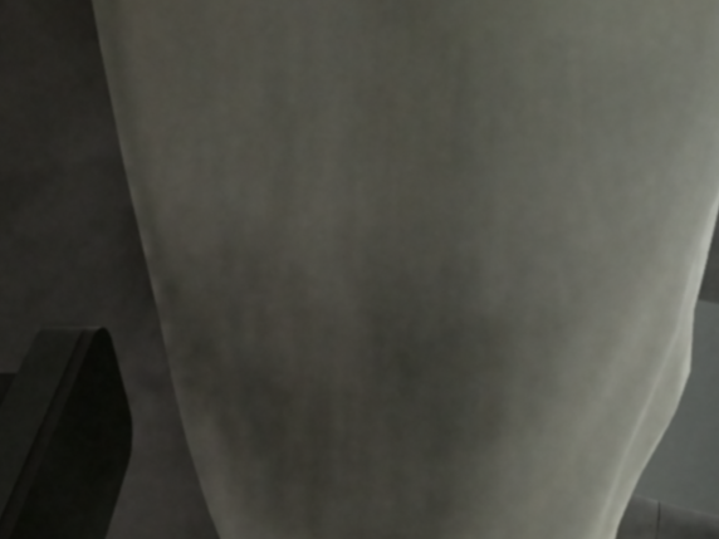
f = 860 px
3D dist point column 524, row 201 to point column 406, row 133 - 1.6 cm.
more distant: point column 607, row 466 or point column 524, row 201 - Point column 607, row 466.
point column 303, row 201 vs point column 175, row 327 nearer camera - Point column 303, row 201.
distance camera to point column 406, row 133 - 8.0 cm.
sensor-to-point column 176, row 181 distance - 9.3 cm.
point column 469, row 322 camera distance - 9.6 cm.
